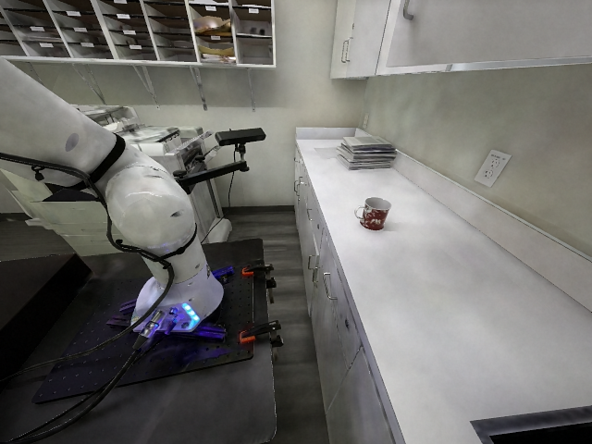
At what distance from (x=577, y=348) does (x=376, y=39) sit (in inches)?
46.57

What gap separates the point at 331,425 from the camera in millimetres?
757

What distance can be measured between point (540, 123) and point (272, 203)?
1.978 m

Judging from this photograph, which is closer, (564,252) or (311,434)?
(564,252)

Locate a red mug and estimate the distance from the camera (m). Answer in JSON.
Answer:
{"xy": [371, 214], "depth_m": 0.693}

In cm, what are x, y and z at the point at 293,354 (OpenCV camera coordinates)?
(-1.4, 78.2, 113.9)

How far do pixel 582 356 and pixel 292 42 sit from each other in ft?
6.763

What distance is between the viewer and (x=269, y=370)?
0.464 m

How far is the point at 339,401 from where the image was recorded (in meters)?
0.633

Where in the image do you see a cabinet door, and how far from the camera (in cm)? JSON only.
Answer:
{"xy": [330, 348], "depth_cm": 73.1}

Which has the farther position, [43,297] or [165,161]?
[165,161]

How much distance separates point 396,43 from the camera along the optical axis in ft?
1.430

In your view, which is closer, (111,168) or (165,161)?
(111,168)

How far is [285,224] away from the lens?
218.5 cm

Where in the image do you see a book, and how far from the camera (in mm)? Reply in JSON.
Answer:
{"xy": [362, 140], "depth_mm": 1250}

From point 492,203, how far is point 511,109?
0.313m

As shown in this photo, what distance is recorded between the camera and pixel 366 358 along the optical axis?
42.9cm

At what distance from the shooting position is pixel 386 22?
0.782 metres

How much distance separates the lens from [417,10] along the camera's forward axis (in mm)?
387

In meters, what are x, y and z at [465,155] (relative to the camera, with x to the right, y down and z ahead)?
(0.712, -0.278, 0.812)
